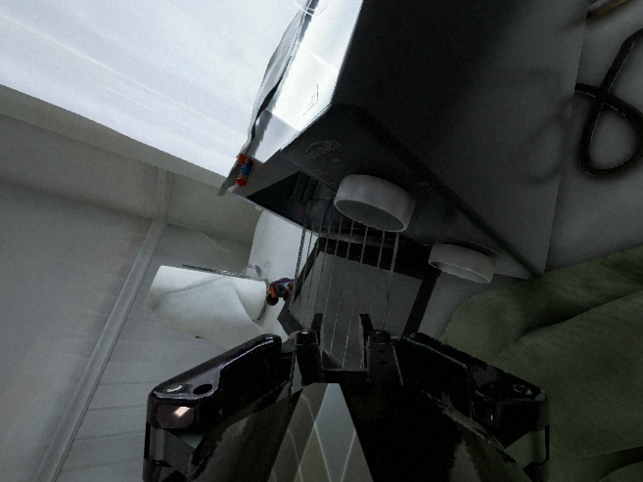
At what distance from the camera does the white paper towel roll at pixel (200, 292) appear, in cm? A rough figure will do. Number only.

61

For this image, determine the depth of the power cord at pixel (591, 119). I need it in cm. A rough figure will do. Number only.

15

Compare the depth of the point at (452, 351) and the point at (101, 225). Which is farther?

point at (101, 225)

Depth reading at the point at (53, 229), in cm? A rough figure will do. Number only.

116

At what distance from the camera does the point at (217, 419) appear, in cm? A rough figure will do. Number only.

8

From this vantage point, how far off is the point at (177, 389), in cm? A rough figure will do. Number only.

8

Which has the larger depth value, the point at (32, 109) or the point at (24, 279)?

point at (24, 279)

